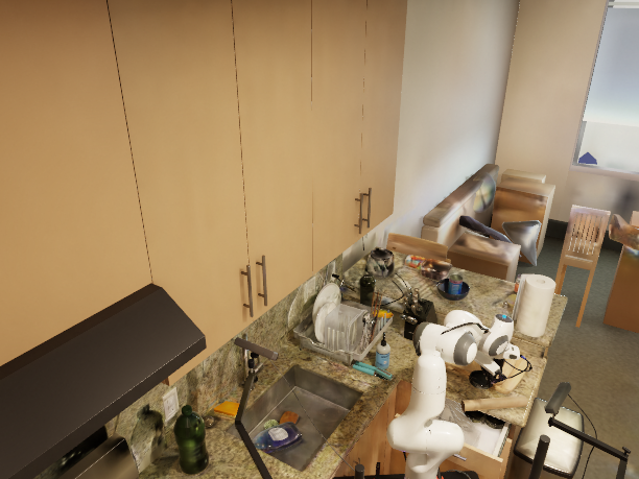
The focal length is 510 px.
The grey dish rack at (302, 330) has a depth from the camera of 2.68 meters.
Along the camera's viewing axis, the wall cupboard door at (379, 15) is 2.09 meters out.
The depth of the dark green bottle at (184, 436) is 1.86 meters.
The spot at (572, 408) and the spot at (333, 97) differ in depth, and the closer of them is the spot at (333, 97).
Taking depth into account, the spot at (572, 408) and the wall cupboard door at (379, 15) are 2.83 meters apart.
